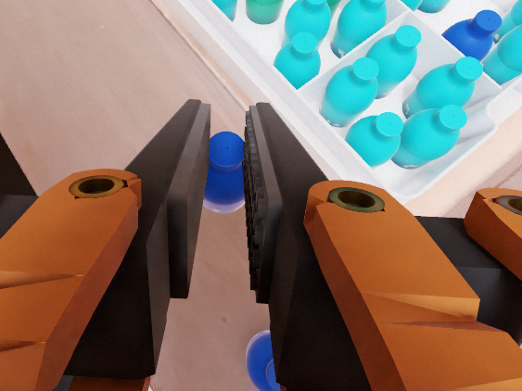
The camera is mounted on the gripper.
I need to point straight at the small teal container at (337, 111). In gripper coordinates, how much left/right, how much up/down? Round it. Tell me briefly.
The gripper should go 0.06 m right and 0.01 m down.

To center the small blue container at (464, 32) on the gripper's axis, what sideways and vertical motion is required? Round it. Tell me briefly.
0.12 m right and 0.03 m up.

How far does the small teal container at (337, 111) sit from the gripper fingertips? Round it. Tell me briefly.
Looks like 0.10 m.

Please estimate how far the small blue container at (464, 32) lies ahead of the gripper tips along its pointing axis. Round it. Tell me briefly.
Roughly 0.10 m.

